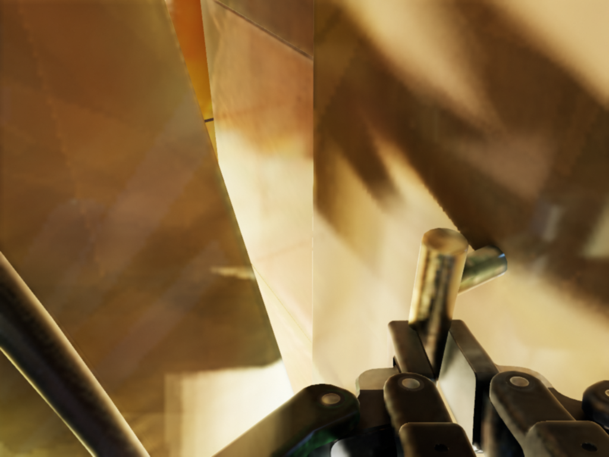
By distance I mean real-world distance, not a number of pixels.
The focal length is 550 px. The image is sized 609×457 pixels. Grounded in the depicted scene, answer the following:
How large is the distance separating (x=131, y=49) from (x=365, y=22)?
0.11 m

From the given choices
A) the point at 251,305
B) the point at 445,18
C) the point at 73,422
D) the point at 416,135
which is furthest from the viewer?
the point at 416,135

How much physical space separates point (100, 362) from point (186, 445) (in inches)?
1.70

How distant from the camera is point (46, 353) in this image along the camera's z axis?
89 millimetres

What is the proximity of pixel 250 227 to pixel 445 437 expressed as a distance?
0.76 meters

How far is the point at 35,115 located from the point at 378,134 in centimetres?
13.0

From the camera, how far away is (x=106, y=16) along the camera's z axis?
7.9cm

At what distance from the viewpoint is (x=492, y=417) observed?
0.409 ft

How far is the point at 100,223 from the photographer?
0.10m

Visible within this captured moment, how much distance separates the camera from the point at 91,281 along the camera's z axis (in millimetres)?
101

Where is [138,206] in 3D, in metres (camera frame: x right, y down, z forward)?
(-0.030, -0.004, 0.098)

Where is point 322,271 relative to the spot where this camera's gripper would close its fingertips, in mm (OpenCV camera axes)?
(-28, -16, 103)

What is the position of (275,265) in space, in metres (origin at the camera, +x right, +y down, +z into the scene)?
(-0.042, 0.053, 0.794)

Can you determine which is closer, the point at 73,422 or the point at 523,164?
the point at 73,422

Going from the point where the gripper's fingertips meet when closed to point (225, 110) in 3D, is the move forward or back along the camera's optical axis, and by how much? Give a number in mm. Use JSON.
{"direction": "forward", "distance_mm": 612}

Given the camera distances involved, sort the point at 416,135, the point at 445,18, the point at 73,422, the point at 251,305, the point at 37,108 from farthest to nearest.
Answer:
the point at 416,135, the point at 445,18, the point at 251,305, the point at 73,422, the point at 37,108

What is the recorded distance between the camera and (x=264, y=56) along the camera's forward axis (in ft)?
2.00

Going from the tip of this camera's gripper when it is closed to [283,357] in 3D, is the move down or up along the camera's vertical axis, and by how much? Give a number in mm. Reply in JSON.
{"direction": "down", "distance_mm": 174}

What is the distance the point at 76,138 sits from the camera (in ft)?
0.28

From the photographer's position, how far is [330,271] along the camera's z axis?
263 mm

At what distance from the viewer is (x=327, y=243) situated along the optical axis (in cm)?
25.6

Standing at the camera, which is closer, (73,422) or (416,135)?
(73,422)

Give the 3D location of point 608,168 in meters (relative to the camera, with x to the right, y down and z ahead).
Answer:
(0.066, -0.013, 0.119)

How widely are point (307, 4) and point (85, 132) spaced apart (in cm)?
45.7

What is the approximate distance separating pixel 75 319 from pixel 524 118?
11.2cm

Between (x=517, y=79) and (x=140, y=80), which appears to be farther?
(x=517, y=79)

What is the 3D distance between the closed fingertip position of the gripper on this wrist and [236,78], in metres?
0.60
